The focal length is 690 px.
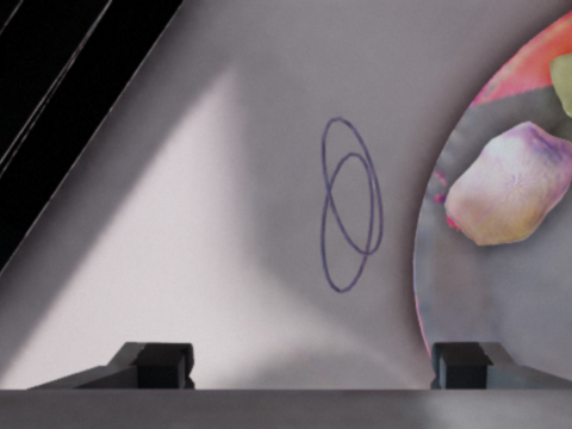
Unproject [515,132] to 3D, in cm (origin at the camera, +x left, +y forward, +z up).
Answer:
(-9.3, 27.7, 3.3)

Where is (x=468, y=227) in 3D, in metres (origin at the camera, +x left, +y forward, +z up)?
(-0.077, 0.286, -0.005)

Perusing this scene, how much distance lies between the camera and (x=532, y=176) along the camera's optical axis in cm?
27.4

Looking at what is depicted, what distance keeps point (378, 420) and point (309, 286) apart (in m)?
0.229

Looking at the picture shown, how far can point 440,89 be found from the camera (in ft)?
1.011

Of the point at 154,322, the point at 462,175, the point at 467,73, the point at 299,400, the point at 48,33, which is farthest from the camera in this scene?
the point at 154,322

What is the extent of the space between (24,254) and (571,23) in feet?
0.890

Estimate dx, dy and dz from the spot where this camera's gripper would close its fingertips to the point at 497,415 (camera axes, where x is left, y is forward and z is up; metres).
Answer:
(-0.023, -0.065, 0.009)

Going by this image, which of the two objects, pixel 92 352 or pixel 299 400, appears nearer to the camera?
pixel 299 400

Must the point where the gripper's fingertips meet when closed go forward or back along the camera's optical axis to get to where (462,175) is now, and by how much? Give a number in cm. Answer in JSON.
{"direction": "forward", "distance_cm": 12.6}

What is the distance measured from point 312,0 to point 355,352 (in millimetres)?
163

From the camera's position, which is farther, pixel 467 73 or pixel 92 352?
pixel 92 352

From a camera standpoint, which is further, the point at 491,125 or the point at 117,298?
the point at 117,298

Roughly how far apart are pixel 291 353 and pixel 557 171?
14.4cm

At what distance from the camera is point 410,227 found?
313 millimetres

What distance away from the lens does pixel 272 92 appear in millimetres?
319

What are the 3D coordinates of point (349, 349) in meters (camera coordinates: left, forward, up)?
(-0.030, 0.319, -0.063)

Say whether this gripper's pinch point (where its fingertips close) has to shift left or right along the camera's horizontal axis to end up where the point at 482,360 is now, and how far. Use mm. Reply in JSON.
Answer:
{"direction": "right", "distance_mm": 34}

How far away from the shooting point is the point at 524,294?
30.3 cm

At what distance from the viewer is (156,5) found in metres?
0.297

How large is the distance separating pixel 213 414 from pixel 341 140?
232 mm

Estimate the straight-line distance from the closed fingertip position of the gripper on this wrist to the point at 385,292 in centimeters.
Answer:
16.3

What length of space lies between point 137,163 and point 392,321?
0.463ft

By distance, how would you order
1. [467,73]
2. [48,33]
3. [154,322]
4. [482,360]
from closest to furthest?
[482,360], [48,33], [467,73], [154,322]

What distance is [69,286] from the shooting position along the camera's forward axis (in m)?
0.338

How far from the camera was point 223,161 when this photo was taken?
1.064ft

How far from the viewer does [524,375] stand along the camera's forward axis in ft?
0.421
